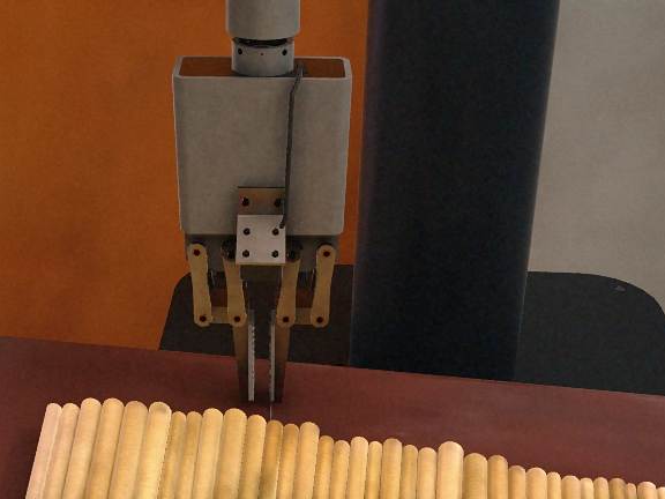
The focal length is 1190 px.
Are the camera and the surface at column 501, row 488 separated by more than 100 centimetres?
Nope.

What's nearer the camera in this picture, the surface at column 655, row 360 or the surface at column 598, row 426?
surface at column 598, row 426

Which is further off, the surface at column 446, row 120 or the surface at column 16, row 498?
surface at column 446, row 120

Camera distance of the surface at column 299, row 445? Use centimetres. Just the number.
66.2

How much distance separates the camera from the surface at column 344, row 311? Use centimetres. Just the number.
125.8

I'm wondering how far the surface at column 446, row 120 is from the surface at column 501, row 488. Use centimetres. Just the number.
37.2

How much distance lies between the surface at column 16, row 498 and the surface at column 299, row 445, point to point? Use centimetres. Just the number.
15.8

